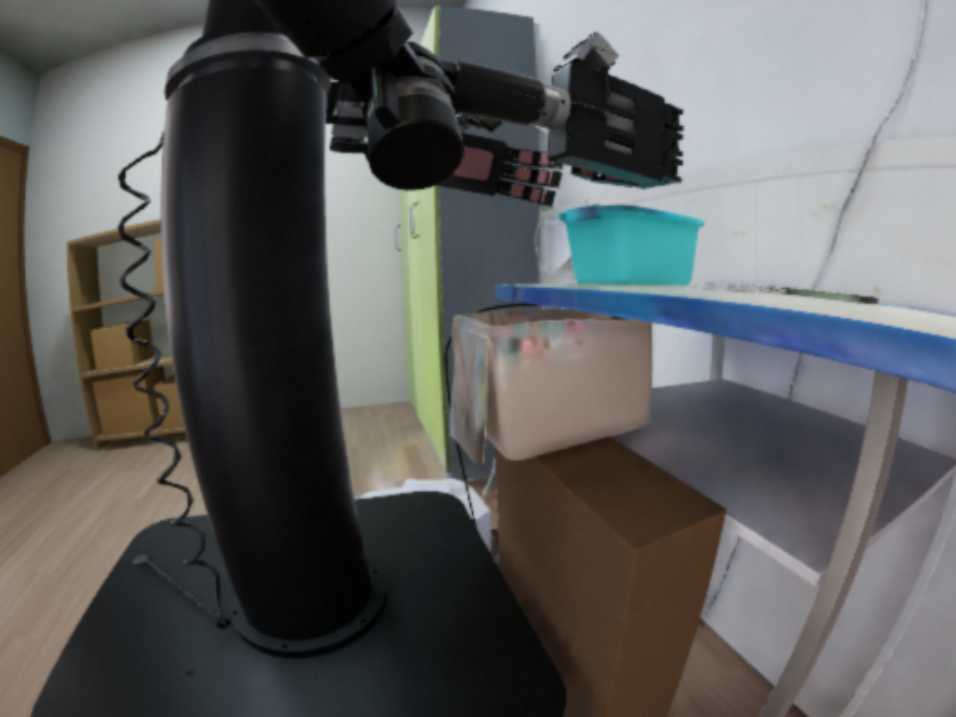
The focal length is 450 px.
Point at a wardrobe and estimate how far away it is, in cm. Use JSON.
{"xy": [432, 204], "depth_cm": 146.3}
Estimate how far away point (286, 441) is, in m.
0.360
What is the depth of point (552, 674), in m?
0.378
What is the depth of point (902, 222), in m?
0.403
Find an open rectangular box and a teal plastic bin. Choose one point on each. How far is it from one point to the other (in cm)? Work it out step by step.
Open rectangular box: pixel (510, 359), depth: about 41.6 cm
Teal plastic bin: pixel (643, 239), depth: about 56.5 cm
Gap in the image plane: about 25.6 cm
Depth gap = 56.5 - 41.6 = 14.9 cm
Total distance = sqrt(gap in the image plane^2 + depth gap^2) = sqrt(25.6^2 + 14.9^2) = 29.6 cm
